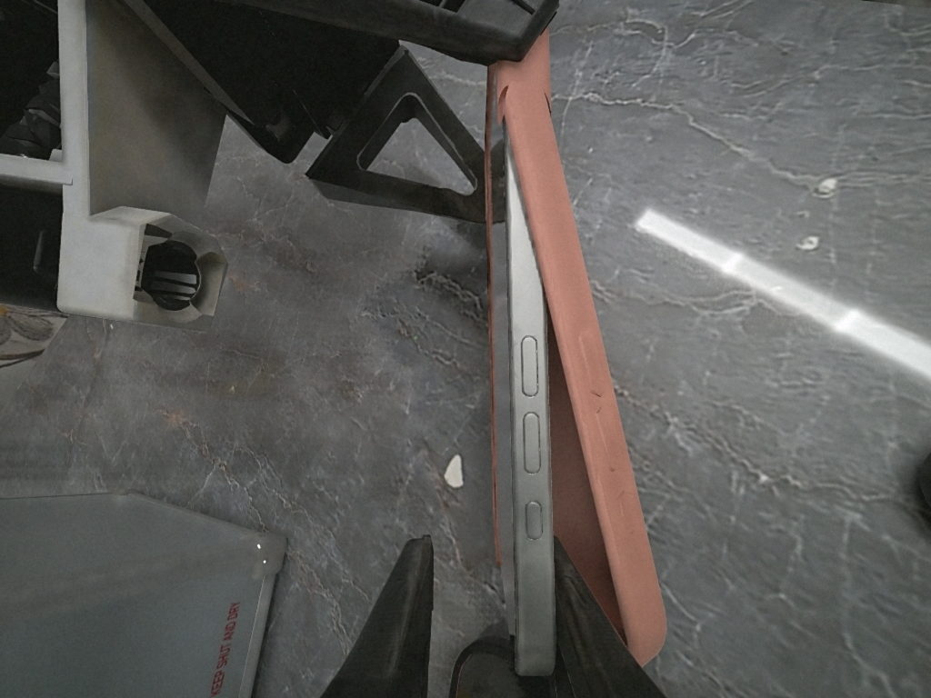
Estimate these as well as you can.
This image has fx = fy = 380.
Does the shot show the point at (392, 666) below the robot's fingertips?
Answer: yep
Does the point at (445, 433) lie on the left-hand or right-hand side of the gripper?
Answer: left
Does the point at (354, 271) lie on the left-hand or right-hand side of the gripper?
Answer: left
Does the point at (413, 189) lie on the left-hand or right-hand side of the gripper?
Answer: left
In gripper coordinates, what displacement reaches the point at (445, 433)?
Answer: left by 0.5 in, down by 0.6 in, forward by 2.7 in
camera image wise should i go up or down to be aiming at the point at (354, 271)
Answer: up
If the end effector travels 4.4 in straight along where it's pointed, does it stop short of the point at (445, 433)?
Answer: nope
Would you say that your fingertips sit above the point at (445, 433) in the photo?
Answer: nope
